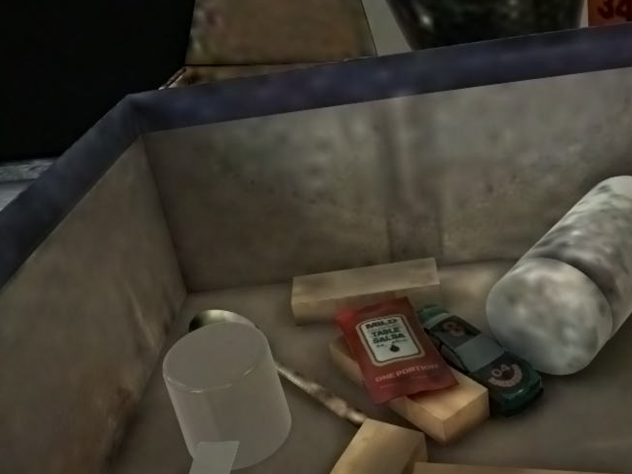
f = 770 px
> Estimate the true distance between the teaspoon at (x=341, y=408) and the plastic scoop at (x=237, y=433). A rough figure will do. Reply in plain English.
It's about 5 cm.
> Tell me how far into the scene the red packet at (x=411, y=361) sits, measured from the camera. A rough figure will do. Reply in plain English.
Looks like 32 cm.
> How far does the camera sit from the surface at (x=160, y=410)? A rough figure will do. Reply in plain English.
It's about 35 cm away.
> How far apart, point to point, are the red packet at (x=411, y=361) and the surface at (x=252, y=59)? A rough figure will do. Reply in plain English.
I get 55 cm.
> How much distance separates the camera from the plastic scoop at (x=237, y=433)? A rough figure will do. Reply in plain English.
Approximately 30 cm.
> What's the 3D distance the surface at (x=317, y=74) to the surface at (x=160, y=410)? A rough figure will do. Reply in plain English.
About 18 cm.
